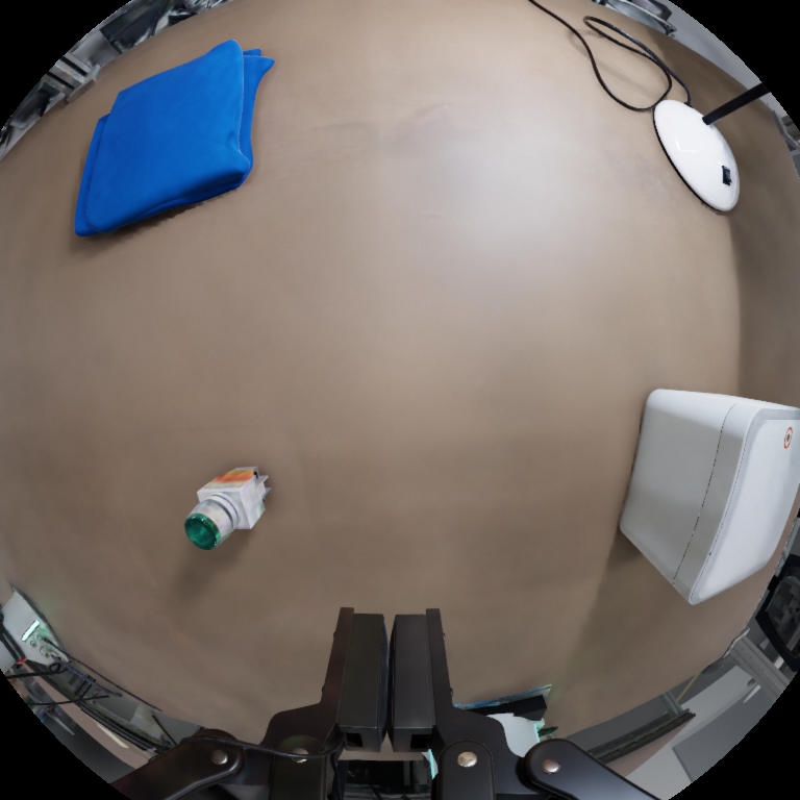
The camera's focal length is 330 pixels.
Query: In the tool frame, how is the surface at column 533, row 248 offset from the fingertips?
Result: 10.2 centimetres right, then 17.6 centimetres up, then 14.3 centimetres forward.
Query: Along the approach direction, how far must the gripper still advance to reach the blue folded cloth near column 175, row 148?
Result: 11.4 centimetres.
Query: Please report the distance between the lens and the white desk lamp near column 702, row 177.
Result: 17.6 centimetres.
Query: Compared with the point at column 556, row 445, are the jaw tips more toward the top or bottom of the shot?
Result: Bottom.
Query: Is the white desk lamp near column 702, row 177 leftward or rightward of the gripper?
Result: Right.
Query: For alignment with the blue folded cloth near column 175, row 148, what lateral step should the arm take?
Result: 17.9 centimetres left.
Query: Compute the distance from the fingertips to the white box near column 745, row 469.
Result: 22.0 centimetres.
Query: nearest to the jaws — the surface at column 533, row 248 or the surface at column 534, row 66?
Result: The surface at column 533, row 248.
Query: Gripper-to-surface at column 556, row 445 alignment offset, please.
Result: 12.6 centimetres right, then 2.6 centimetres up.
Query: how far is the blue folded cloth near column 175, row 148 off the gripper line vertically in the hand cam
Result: 27.4 centimetres up.
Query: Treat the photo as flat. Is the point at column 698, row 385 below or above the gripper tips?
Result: Above.
